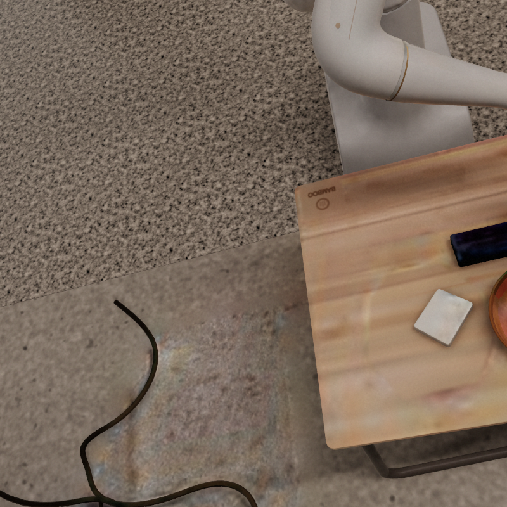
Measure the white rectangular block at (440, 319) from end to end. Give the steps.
True size ≈ 9.7 cm
Endpoints: (430, 338), (455, 295)
Apparent size = √((455 − 430)² + (338 − 295)²) = 50 px
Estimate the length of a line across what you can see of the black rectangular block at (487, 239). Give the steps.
True size ≈ 6.8 cm
Endpoints: (484, 226), (492, 260)
Apparent size = √((492 − 484)² + (260 − 226)²) = 35 px
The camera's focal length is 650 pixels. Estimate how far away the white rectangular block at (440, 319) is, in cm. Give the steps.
Depth = focal length × true size / apparent size = 650 × 9.7 / 50 = 126.1 cm
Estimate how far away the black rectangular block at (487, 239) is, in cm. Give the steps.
Depth = focal length × true size / apparent size = 650 × 6.8 / 35 = 126.3 cm
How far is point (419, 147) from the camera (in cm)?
171.7
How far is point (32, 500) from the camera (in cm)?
179.0
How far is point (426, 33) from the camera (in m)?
1.824
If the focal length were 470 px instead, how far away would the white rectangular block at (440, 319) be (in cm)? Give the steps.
Depth = focal length × true size / apparent size = 470 × 9.7 / 50 = 91.2 cm
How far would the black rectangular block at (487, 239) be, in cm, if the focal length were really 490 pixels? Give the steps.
Depth = focal length × true size / apparent size = 490 × 6.8 / 35 = 95.2 cm
